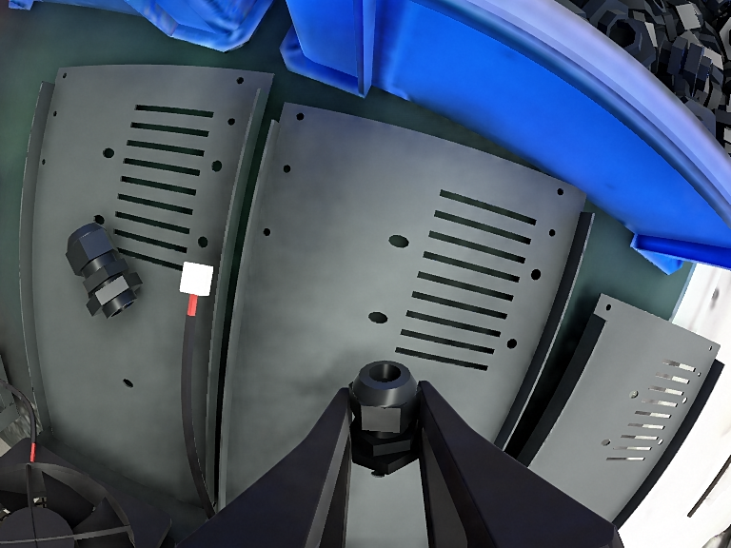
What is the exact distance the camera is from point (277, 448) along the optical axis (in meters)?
0.135

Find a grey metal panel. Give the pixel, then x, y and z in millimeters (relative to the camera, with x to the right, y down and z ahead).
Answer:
(554, 454), at (83, 79, 130)

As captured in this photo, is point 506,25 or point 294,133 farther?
point 294,133

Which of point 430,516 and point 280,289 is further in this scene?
point 280,289

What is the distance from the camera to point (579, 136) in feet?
0.247

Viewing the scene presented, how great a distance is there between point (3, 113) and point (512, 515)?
0.259 m

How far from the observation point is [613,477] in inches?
5.44

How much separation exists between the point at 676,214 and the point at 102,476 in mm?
274

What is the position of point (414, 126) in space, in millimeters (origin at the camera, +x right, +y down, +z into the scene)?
(17, -50, 114)

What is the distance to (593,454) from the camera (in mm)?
132

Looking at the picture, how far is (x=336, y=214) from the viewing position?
0.378 ft

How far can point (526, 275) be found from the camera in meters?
0.119

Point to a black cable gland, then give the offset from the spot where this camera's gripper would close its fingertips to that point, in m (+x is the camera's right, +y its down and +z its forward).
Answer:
(379,440), offset (-0.002, 0.008, -0.015)

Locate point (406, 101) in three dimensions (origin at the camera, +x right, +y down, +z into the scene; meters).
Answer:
(0.014, -0.059, 0.112)

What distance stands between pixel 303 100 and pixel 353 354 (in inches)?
3.57

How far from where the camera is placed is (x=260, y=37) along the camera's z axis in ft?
0.352

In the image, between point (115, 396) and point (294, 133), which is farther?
point (115, 396)

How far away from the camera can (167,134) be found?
109mm

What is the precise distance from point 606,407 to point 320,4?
17.8 centimetres
